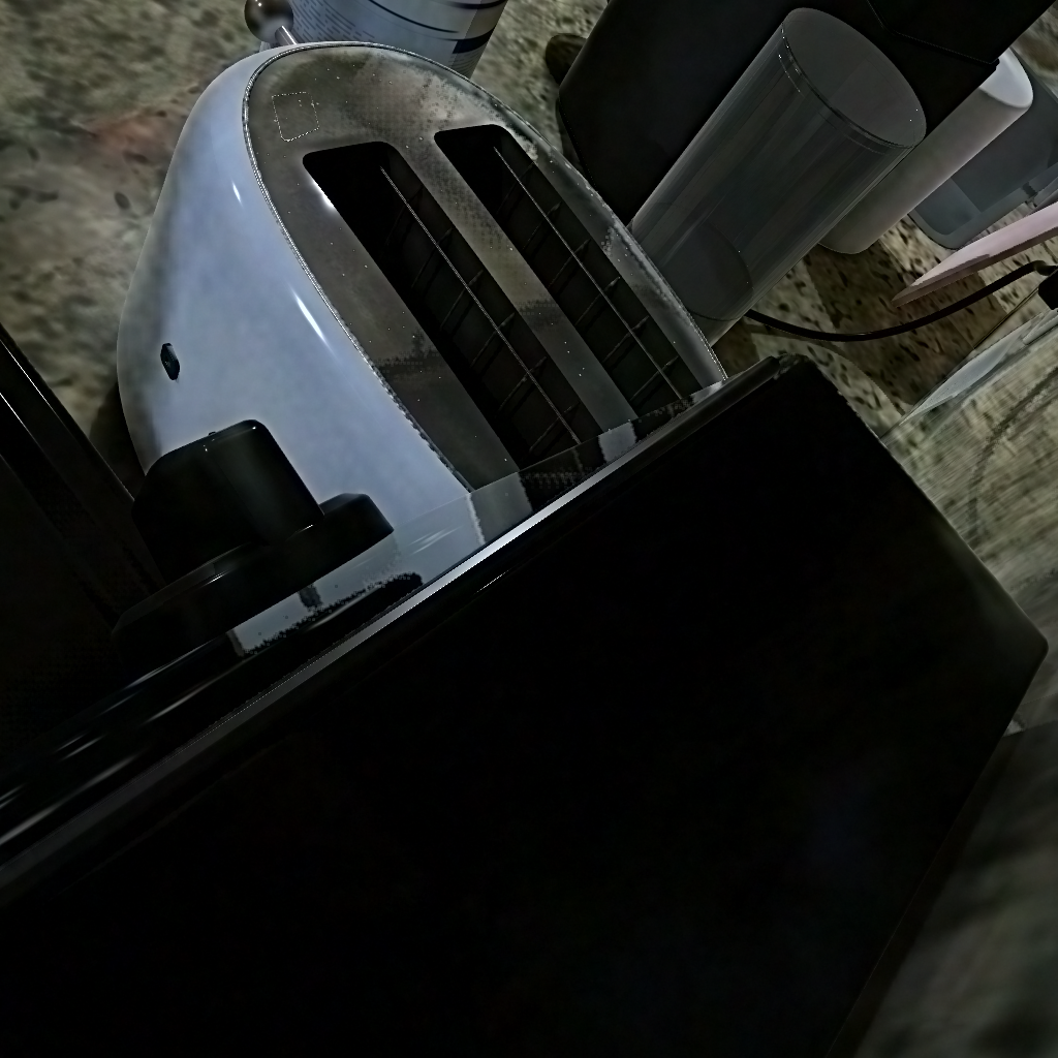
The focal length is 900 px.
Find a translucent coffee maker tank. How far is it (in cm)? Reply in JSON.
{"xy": [714, 212], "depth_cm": 47.0}
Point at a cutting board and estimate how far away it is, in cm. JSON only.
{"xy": [988, 251], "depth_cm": 79.7}
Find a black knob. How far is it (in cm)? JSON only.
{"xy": [209, 525], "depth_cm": 13.1}
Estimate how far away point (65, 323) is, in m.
0.448
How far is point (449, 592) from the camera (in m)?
0.088
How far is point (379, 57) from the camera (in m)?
0.349
